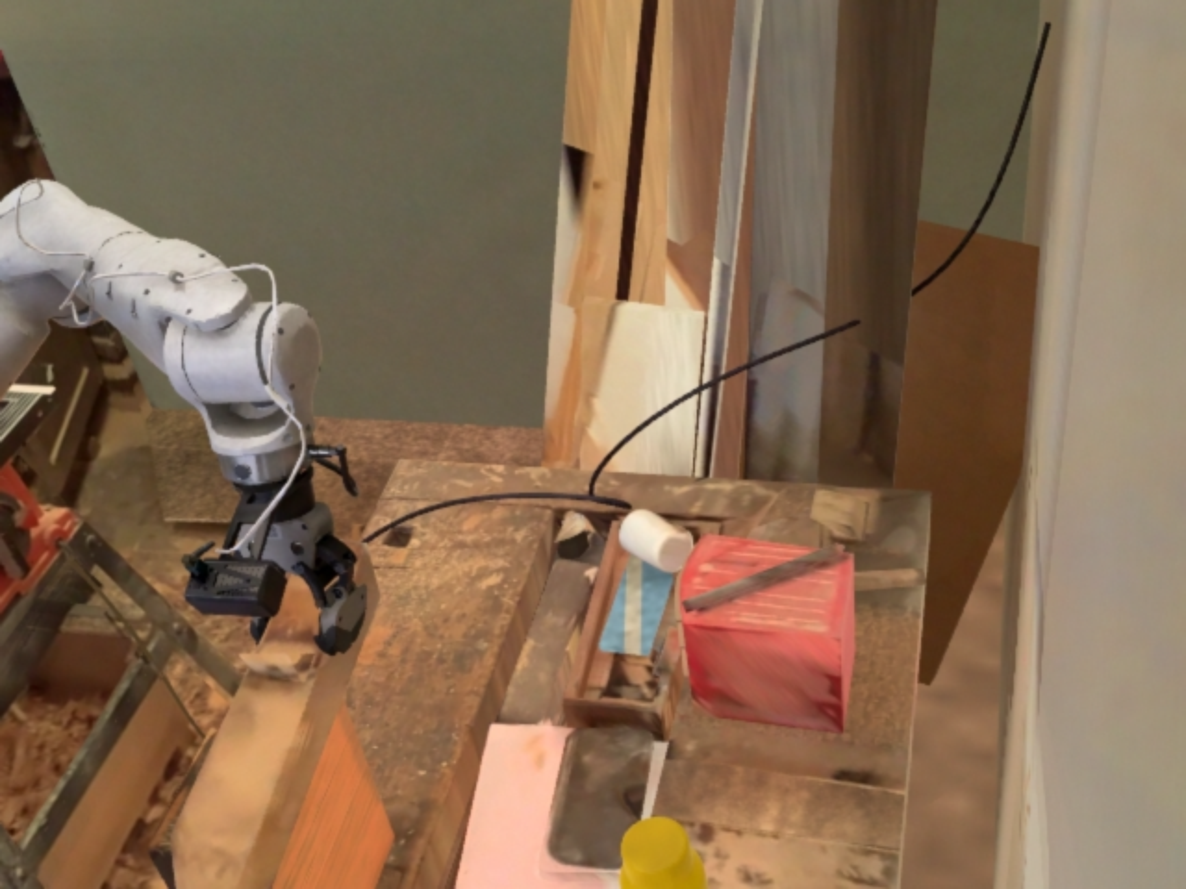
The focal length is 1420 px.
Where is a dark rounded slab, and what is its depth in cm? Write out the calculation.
Position in the image: (590, 812)
Opposite edges: (552, 795), (641, 815)
Size in the image = √((641 - 552)² + (815 - 795)²) = 91 px
Actual size ≈ 9.0 cm
Distance = focal length × actual size / size in the image = 1420 × 9.0 / 91 = 140.4 cm
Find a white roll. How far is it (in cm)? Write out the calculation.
Position in the image: (660, 543)
Opposite edges: (644, 560), (665, 518)
Size in the image = √((665 - 644)² + (560 - 518)²) = 47 px
Actual size ≈ 5.3 cm
Distance = focal length × actual size / size in the image = 1420 × 5.3 / 47 = 160.1 cm
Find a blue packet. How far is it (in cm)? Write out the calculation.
Position in the image: (627, 615)
Opposite edges: (613, 601), (661, 617)
Size in the image = √((661 - 613)² + (617 - 601)²) = 51 px
Actual size ≈ 5.9 cm
Distance = focal length × actual size / size in the image = 1420 × 5.9 / 51 = 164.3 cm
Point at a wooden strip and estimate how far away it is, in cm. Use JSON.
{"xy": [894, 576], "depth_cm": 154.0}
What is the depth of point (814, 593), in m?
1.356
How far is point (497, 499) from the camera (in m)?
1.698
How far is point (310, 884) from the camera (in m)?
1.199
